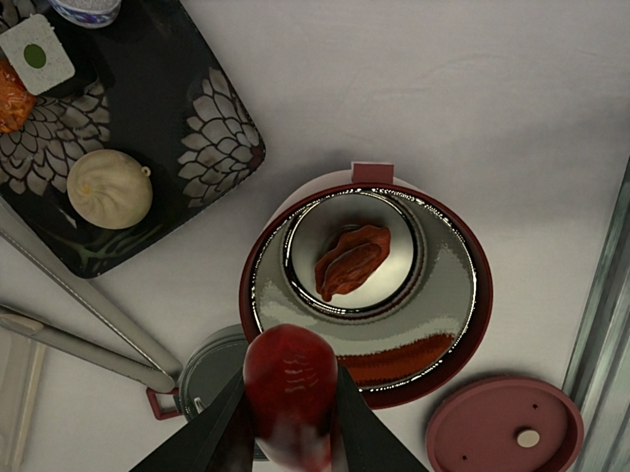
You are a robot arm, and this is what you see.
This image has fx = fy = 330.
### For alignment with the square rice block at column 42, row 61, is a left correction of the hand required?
yep

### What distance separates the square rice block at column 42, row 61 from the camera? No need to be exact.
22 centimeters

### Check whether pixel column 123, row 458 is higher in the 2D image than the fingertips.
nope

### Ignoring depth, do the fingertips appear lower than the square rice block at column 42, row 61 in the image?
yep

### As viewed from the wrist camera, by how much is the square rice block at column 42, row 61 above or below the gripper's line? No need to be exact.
16 centimeters up

